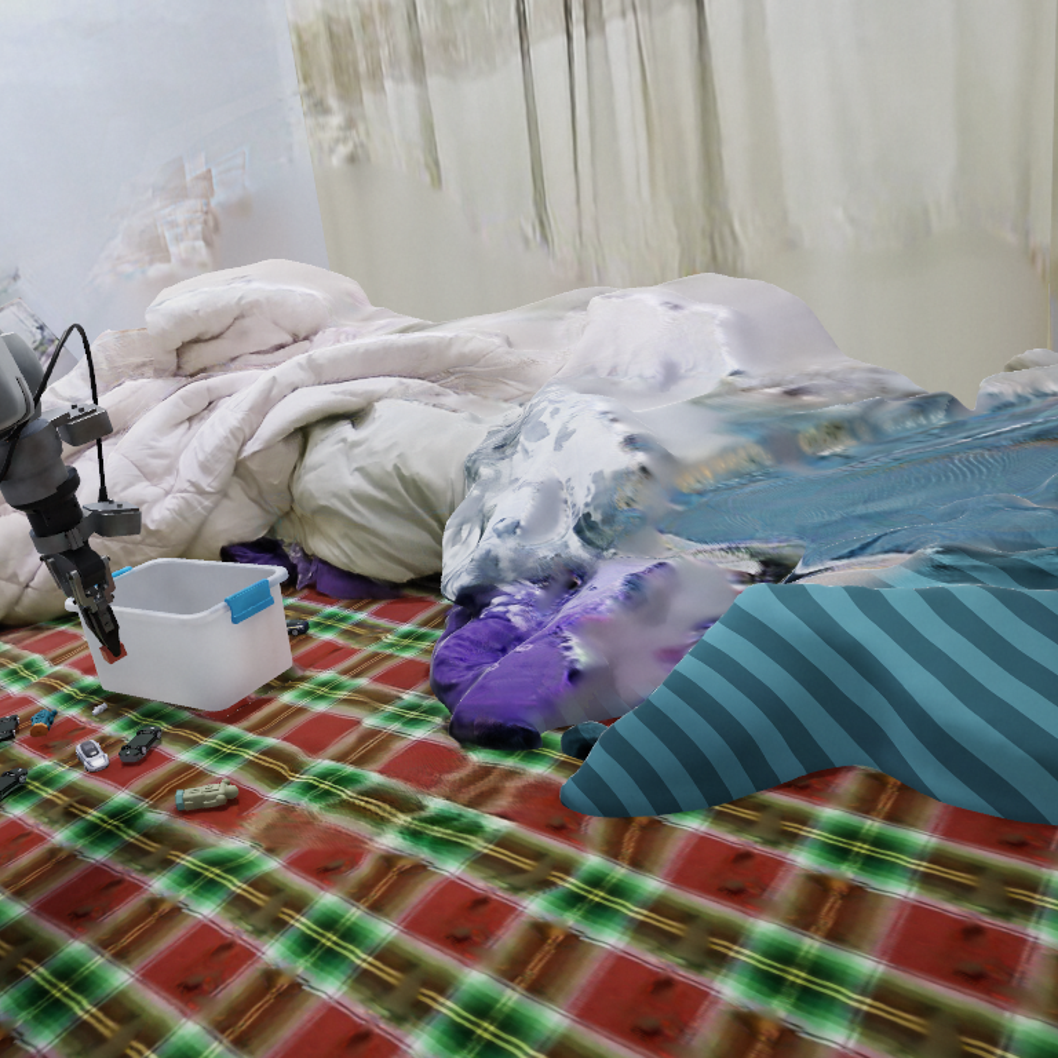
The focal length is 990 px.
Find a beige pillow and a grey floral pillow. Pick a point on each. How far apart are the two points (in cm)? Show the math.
Beige pillow: pixel (383, 511), depth ≈ 141.3 cm
Grey floral pillow: pixel (565, 506), depth ≈ 124.2 cm
Offset in the image plane ≈ 22.8 cm
Depth offset = 141.3 - 124.2 = 17.1 cm
Total distance = √(offset in the image plane² + depth offset²) = √(22.8² + 17.1²) = 28.5 cm
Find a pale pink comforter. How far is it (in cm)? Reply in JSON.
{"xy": [203, 402], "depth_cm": 165.5}
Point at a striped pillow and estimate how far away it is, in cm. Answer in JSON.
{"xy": [952, 650], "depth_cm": 85.0}
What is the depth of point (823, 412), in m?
1.325
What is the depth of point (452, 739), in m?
1.036
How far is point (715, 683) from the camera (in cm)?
89.0
